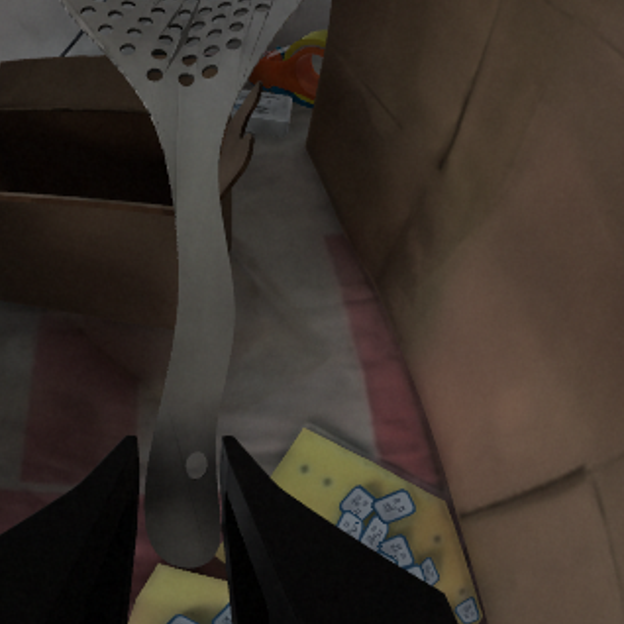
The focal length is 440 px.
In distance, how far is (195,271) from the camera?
11.6 centimetres

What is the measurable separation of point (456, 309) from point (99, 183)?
30.5 cm

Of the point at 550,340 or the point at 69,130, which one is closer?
the point at 550,340

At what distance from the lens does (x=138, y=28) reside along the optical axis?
13.4 cm

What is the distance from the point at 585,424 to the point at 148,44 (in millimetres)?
263

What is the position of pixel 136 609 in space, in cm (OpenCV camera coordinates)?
(-10.0, 19.8, 22.5)

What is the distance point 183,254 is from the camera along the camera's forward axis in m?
0.116

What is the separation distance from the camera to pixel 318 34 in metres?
0.492

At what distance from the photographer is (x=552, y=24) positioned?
0.165 meters

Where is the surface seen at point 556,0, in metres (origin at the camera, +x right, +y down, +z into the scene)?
(0.131, -0.142, 0.156)

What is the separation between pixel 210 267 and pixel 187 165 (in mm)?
33

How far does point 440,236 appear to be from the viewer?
0.305 metres

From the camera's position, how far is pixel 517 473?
247 mm

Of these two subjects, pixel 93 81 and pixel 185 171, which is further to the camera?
pixel 93 81

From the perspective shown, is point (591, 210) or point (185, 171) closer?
point (185, 171)

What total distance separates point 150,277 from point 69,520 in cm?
24.8

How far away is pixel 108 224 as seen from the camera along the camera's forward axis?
0.240 m
